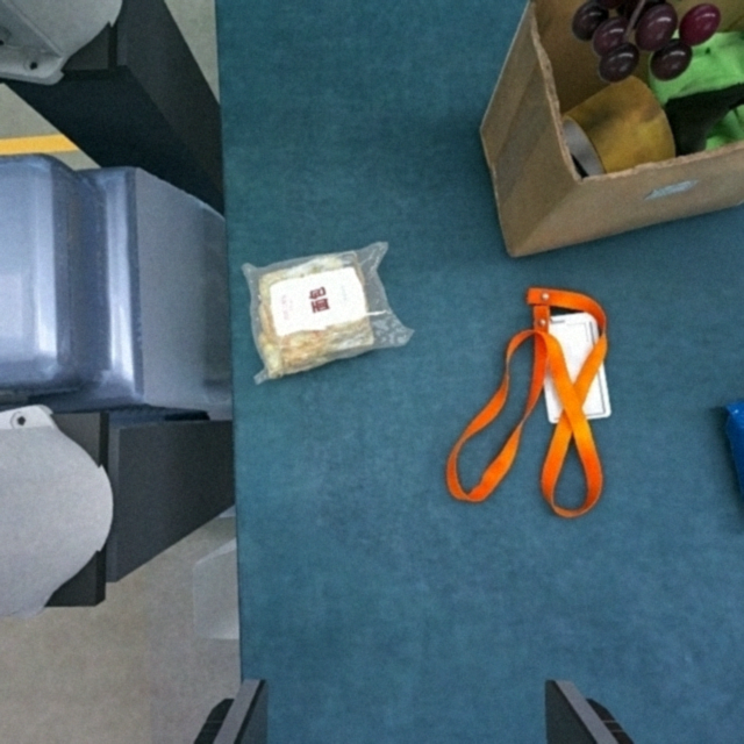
Test item: indicate whether the orange lanyard located at (x=569, y=401) is located left or right of the gripper.
Answer: Right.
Advance the TCP 4 centimetres along its approach direction: would it remain short of the dark red grapes located at (x=607, y=33)? True or false?
Answer: True.
Tell me the sideways offset of the dark red grapes located at (x=607, y=33) relative to the end effector. Roughly is fine. Don't use digits.
Answer: Right by eleven centimetres.
Report the depth value at the bread bag located at (x=357, y=312). Roughly is fine. Don't use digits.
Answer: Forty centimetres.
Looking at the image, how far left or right of the fingertips is the point at (x=317, y=177)? Roughly is fine. Don't use digits.
Answer: Left by six centimetres.
What offset, measured in the gripper's frame, separates the fingertips from the point at (x=324, y=278)? Roughly is fine. Don't use digits.
Answer: Left by five centimetres, up by twenty centimetres, forward by twenty-three centimetres.
I'd like the distance from the camera to the orange lanyard located at (x=569, y=401). Roughly is fine. Don't use digits.
Answer: Forty-four centimetres.
